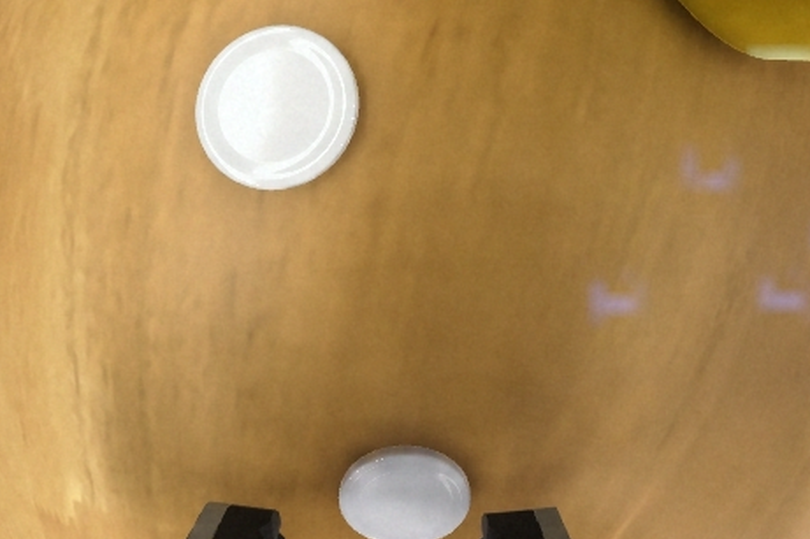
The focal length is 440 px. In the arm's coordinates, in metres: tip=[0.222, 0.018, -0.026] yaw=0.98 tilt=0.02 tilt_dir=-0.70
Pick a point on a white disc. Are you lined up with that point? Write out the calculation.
White disc: at (406, 504)
Where the gripper would land: (382, 504)
Offset right in the picture ≈ 0.005 m
Offset up in the picture ≈ 0.000 m
Picture right, in the arm's axes = (cos(yaw), sin(yaw)) = (cos(0.98), sin(0.98)) = (0.557, 0.830)
Picture up, in the arm's axes = (-sin(yaw), cos(yaw)) = (-0.830, 0.557)
Move = offset right × picture right + offset up × picture up = 0.005 × (0.557, 0.830) + 0.000 × (-0.830, 0.557) = (0.003, 0.004) m
Target = tip + move = (0.222, 0.018) + (0.003, 0.004) = (0.225, 0.022) m
Distance to move = √(0.003² + 0.004²) = 0.005 m
Lined up (within 0.02 m)? 0.005 < 0.02, so yes
